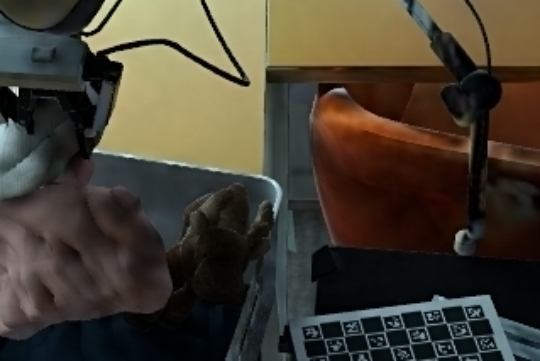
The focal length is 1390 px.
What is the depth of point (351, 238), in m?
1.872
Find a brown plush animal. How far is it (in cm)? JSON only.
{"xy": [209, 261], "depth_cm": 125.5}
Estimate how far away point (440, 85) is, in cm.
218.9
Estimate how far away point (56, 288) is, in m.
1.246
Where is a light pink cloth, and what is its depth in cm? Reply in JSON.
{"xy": [90, 275], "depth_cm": 124.0}
